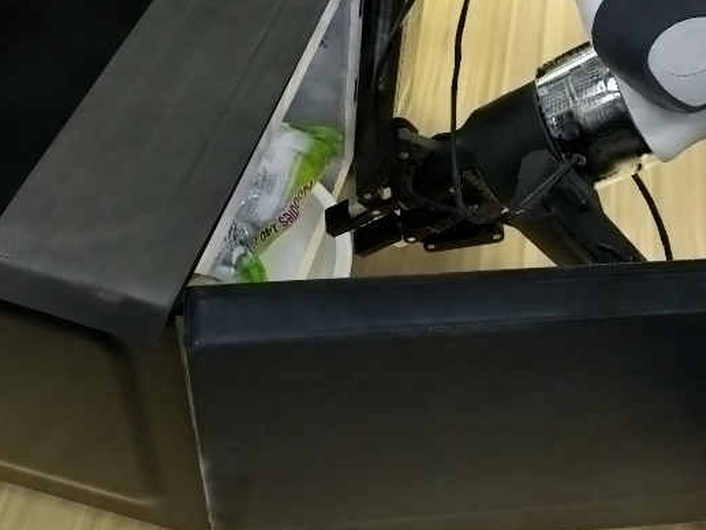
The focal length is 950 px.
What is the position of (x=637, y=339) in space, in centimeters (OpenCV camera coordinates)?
(13.1, 3.4, 43.8)

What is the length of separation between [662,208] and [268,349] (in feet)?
1.69

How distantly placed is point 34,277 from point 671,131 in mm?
359

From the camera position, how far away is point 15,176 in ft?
1.49

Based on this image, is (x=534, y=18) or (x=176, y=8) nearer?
(x=176, y=8)

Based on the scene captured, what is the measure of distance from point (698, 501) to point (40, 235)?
0.43 m

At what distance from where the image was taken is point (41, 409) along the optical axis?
1.691 feet

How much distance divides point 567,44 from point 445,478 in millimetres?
566

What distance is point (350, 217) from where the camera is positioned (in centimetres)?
66.6

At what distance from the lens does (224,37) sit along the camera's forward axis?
527 mm

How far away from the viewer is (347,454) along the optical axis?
0.49 meters

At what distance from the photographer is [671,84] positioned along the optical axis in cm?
48.7

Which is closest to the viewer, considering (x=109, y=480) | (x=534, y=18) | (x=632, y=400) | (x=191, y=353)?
(x=191, y=353)

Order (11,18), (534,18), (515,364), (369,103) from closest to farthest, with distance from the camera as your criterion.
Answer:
1. (515,364)
2. (11,18)
3. (369,103)
4. (534,18)

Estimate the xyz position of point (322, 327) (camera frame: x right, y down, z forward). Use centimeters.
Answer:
(-1.3, 2.7, 41.0)

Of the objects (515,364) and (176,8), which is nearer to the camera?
(515,364)

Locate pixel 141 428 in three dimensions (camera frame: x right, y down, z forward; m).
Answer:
(-0.111, 0.085, 0.503)

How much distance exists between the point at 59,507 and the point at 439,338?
0.33 m

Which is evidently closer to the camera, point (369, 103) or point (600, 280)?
point (600, 280)

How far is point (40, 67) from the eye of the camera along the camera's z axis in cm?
50.3

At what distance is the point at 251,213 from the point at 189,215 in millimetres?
201

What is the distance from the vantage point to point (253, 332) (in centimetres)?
40.7

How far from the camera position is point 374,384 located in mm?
444
